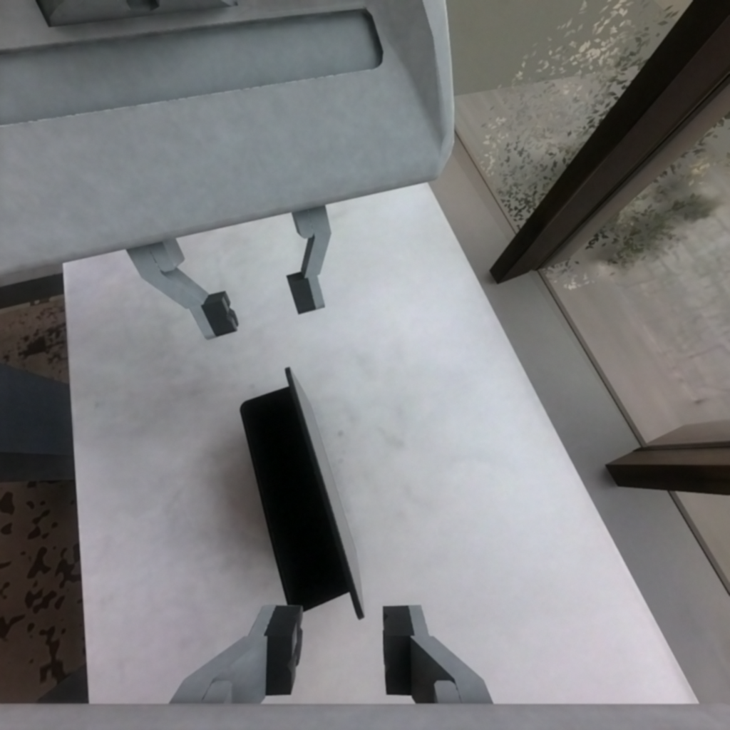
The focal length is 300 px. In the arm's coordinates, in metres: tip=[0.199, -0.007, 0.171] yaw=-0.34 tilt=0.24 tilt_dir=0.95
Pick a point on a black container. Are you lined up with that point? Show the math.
Black container: at (315, 515)
Going straight down, the gripper lands at: (343, 544)
Gap right in the image: about -0.022 m
Gap up in the image: about 0.020 m
Image right, in the arm's axes = (cos(yaw), sin(yaw)) = (cos(-0.34), sin(-0.34)) = (0.943, -0.333)
Image up, in the arm's axes = (-sin(yaw), cos(yaw)) = (0.333, 0.943)
Move = gap right * image right + gap up * image up = -0.022 * (0.943, -0.333) + 0.020 * (0.333, 0.943) = (-0.014, 0.026) m
New position = tip + move = (0.199, -0.007) + (-0.014, 0.026) = (0.185, 0.019) m
Length of the move = sqrt((-0.014)^2 + 0.026^2) = 0.030 m
Lined up (within 0.02 m)? 0.030 >= 0.02, so no
